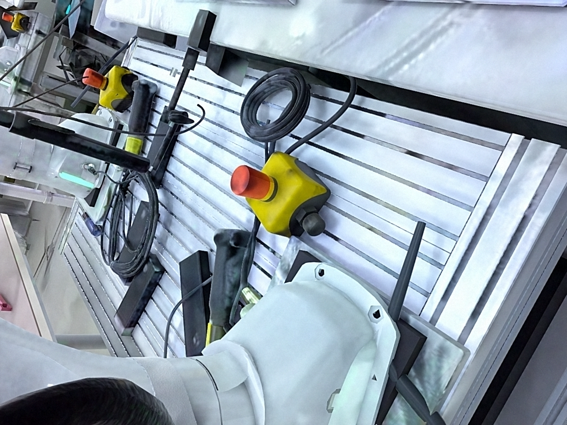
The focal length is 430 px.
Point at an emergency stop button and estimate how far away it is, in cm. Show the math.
Position in the image: (293, 204)
Edges: (262, 168), (319, 234)
Span in the image = sqrt((319 - 262)^2 + (234 - 168)^2) = 87 px
Actual span: about 10.8 cm
Distance = focal length * actual span / span in the image = 430 * 10.8 / 87 = 53.4 cm
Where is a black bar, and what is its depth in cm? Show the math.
Position in the image: (134, 299)
Edges: (119, 331), (158, 258)
Span in the image = sqrt((158 - 119)^2 + (331 - 258)^2) = 83 px
Actual span: about 15.9 cm
Distance = focal length * actual span / span in the image = 430 * 15.9 / 83 = 82.4 cm
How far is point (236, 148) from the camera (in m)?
0.679
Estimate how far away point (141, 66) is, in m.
1.014
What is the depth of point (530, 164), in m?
0.368
